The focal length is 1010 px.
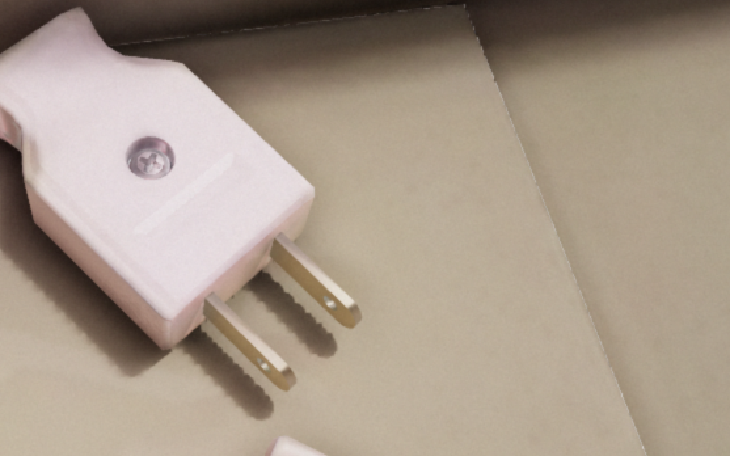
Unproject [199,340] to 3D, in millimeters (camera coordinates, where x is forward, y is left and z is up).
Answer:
(138, 23, -15)

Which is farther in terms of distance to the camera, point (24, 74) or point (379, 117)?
point (379, 117)

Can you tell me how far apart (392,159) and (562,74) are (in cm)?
3.7

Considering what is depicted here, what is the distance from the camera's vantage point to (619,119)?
17.1 centimetres

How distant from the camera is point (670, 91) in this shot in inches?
6.92

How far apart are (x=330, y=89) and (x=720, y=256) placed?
6.8cm

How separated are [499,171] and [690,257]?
0.034 meters

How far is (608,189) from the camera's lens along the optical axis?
0.541ft

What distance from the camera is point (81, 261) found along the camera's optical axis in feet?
0.442

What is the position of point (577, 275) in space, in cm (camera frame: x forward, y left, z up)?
(15.7, -3.3, -0.7)

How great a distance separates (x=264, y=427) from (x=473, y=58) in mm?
71

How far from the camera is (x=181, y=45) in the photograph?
15.7cm

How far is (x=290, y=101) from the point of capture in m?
0.157

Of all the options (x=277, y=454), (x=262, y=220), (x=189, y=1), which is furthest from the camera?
(x=189, y=1)

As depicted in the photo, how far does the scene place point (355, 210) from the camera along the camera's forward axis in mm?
151

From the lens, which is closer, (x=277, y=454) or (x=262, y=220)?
(x=277, y=454)

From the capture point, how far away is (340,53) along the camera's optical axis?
162mm
